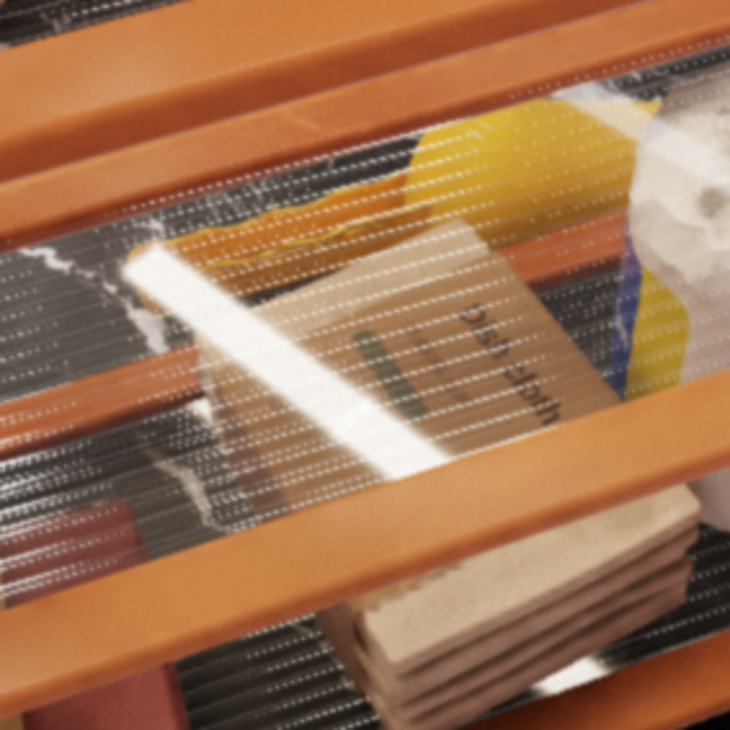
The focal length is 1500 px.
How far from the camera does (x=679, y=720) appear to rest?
43.6 centimetres

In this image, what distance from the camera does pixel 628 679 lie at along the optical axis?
44.3cm

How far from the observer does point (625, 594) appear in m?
0.436

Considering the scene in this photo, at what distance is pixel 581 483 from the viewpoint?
320 mm

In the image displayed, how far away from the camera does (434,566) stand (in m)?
0.314

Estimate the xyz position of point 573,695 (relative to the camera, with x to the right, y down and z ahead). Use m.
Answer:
(0.060, 0.095, 0.441)

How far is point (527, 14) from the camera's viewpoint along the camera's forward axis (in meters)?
0.211

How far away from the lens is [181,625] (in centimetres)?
30.4

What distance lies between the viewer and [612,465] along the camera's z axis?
1.058 ft

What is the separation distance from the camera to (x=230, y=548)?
0.314m
